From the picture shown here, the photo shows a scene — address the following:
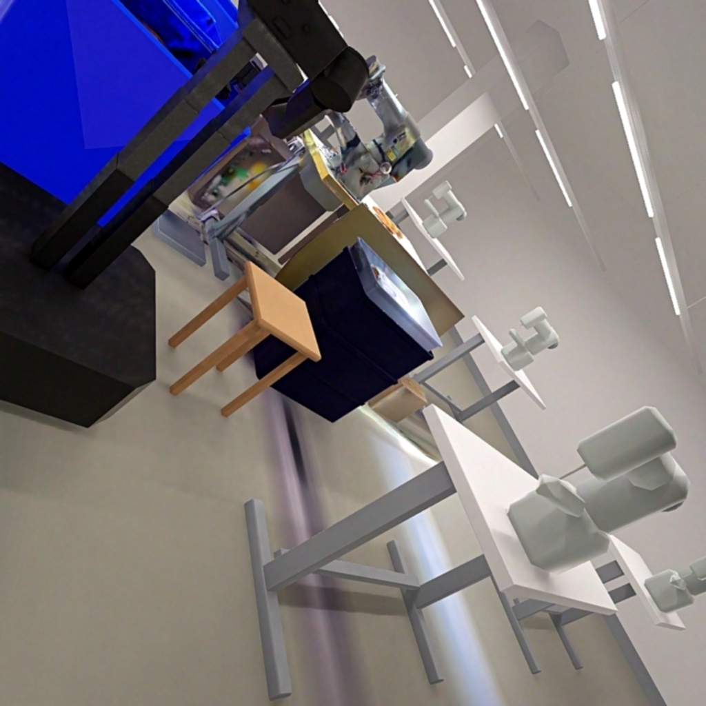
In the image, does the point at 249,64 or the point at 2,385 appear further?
the point at 249,64

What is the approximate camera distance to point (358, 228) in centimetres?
249.3

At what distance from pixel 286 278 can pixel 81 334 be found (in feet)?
4.82

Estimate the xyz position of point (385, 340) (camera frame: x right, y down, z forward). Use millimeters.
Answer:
(153, -57, 2352)

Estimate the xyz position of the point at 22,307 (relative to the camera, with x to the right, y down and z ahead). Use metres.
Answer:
(-0.764, -0.104, 1.159)

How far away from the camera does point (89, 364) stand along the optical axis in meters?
1.23

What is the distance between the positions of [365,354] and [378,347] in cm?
7.3

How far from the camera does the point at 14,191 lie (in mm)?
1365

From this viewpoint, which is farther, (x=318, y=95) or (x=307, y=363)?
(x=307, y=363)

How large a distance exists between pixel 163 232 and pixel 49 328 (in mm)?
1273

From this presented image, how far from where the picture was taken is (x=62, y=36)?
4.260ft

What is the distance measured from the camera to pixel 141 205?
4.031 feet

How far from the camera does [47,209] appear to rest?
1.43m

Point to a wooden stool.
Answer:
(276, 320)

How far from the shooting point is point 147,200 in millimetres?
1223

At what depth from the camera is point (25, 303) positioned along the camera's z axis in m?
1.17

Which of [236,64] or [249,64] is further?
[249,64]

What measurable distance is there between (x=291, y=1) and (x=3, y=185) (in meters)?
0.90
